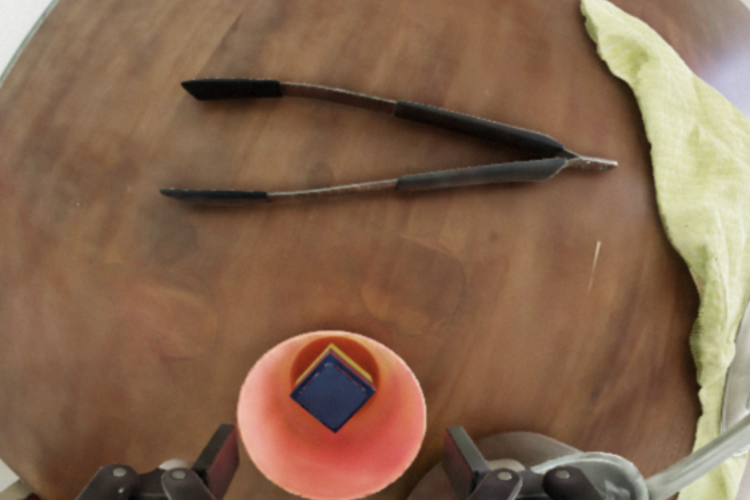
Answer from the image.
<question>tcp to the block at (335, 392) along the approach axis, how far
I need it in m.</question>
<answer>0.027 m in the pointing direction.</answer>
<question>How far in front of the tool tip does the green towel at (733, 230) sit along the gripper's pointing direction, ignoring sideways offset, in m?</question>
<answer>Roughly 0.059 m ahead of the tips.</answer>
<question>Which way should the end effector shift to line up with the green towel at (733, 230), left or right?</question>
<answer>That's right.</answer>
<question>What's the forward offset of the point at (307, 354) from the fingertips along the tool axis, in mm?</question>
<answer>70 mm in the pointing direction.</answer>
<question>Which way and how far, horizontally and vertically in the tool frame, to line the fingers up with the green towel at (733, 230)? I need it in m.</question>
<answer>Go 0.348 m to the right and 0.085 m up.</answer>
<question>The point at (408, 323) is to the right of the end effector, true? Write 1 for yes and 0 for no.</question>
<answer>1</answer>
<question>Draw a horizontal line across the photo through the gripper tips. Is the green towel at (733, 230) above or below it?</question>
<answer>The green towel at (733, 230) appears above the gripper tips in the photo.</answer>
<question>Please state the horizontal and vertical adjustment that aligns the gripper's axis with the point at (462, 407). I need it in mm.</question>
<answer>The sideways and vertical offset from the gripper's axis to the point at (462, 407) is 77 mm to the right and 25 mm down.</answer>
